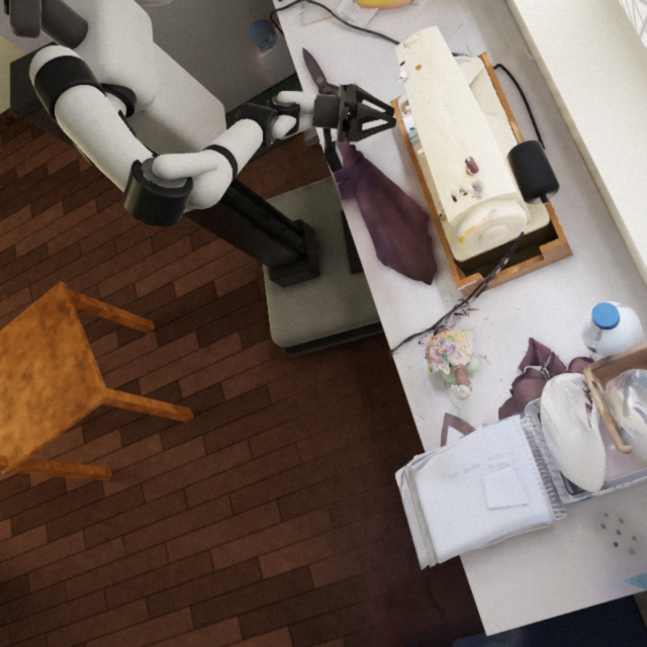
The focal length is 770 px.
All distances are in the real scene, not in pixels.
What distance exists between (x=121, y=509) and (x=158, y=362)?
497mm

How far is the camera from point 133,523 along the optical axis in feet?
8.20

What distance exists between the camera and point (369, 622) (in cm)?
209.1

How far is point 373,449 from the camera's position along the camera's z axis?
7.238 ft

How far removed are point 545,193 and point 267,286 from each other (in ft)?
3.84

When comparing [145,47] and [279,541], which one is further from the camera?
[279,541]

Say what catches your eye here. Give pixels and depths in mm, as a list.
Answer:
- cream sewing machine [463, 113]: 1202 mm
- spiral notebook [474, 491]: 1266 mm
- dark purple fabric [386, 199]: 1526 mm
- white plastic bag [561, 402]: 1152 mm

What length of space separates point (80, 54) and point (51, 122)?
0.20m

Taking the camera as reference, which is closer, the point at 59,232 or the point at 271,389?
the point at 271,389

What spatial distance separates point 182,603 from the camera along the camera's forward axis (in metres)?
2.35

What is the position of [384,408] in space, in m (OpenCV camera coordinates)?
(0.177, 0.247, 2.221)

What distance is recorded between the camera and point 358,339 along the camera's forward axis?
7.583 ft

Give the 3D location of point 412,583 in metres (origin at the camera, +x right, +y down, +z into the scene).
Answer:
(0.241, 0.700, 2.066)

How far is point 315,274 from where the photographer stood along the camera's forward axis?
2.18m

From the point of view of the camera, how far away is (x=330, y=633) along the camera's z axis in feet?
6.99

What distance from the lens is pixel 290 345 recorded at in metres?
2.24

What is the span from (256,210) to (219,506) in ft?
3.20

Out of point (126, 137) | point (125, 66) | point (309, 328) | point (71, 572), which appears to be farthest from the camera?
point (71, 572)
